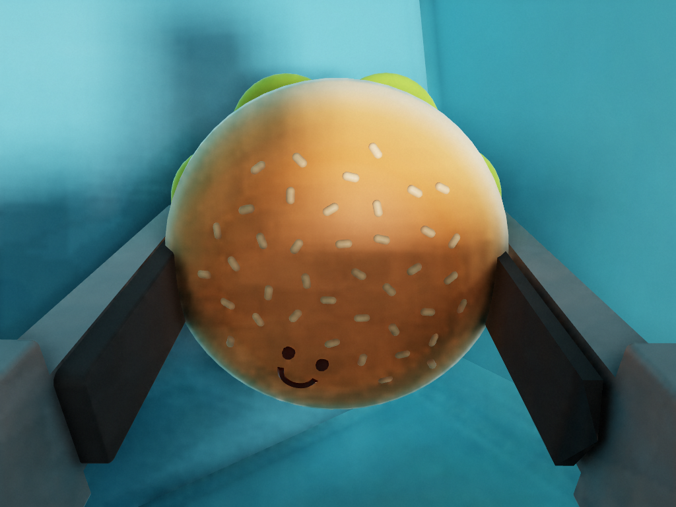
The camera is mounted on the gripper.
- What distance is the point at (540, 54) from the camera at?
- 4.1 in
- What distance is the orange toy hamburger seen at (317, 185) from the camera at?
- 2.3 in
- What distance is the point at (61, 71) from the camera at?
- 3.6 in
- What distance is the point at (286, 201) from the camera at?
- 2.3 in
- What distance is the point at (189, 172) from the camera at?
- 2.6 in
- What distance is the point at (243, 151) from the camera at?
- 2.4 in
